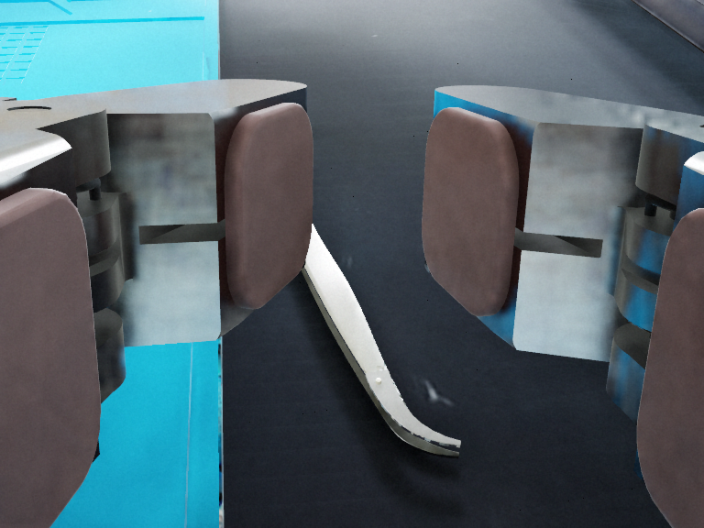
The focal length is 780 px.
From the lens, the curved metal tweezers at 379,380 is about 14.9 cm away.
Between the spot at pixel 143,271 and the curved metal tweezers at 379,380, the distance is 5.8 cm.
The camera sees the spot at pixel 189,309 at a depth of 11.1 cm.
